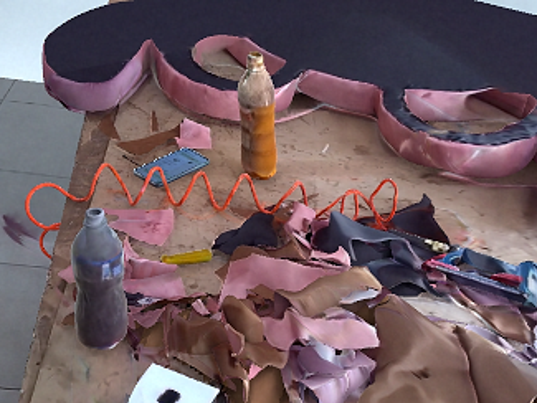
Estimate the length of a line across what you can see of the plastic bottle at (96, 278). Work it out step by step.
Real span: about 7.4 cm
Endpoints: (74, 280), (123, 277)
Apparent span = sqrt((123 - 74)^2 + (280 - 277)^2) = 49 px
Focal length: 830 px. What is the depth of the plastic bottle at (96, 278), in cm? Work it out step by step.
Depth = focal length * real span / apparent span = 830 * 7.4 / 49 = 125.3 cm
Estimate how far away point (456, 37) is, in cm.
248.7
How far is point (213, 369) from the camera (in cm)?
133.2
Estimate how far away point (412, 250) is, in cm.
165.3
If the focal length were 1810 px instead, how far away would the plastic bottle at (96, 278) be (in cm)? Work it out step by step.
Depth = focal length * real span / apparent span = 1810 * 7.4 / 49 = 273.3 cm
